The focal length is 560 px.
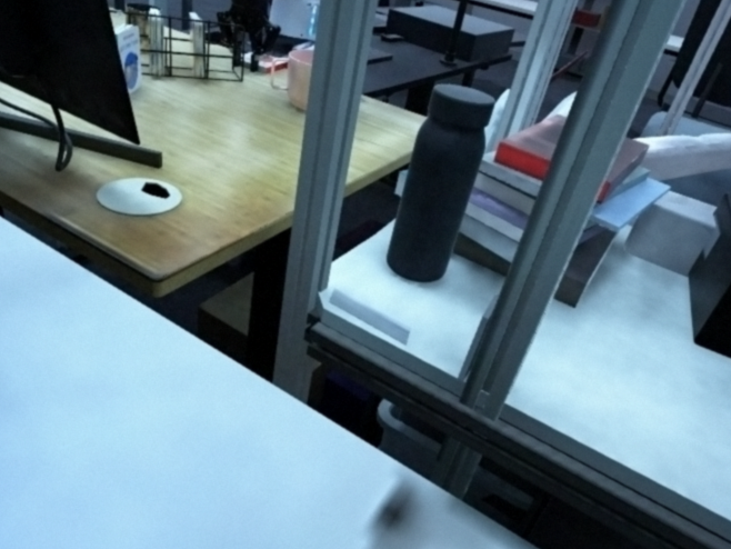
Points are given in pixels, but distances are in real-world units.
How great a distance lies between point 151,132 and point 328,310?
1.359 ft

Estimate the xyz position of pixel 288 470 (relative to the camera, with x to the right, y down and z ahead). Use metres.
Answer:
(-0.039, 0.098, 0.279)

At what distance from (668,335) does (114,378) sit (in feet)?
2.127

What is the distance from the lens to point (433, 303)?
66.2cm

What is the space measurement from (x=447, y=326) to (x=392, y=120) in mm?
561

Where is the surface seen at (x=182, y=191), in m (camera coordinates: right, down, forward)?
(-0.223, -0.101, 0.673)

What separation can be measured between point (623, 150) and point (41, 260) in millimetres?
703

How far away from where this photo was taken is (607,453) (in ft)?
1.678

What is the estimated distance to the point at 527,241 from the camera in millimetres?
455

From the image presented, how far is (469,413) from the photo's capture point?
0.548 meters

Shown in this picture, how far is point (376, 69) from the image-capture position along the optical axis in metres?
1.598

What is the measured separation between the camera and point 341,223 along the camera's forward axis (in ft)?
7.497

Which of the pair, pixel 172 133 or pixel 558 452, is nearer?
pixel 558 452

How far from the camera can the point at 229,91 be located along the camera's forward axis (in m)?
1.032

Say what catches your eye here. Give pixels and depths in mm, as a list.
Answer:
- black drinking bottle [419, 233]: 653 mm
- stacked book [640, 200]: 728 mm

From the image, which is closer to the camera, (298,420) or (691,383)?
(298,420)

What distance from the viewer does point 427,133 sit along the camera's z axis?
60.6 cm
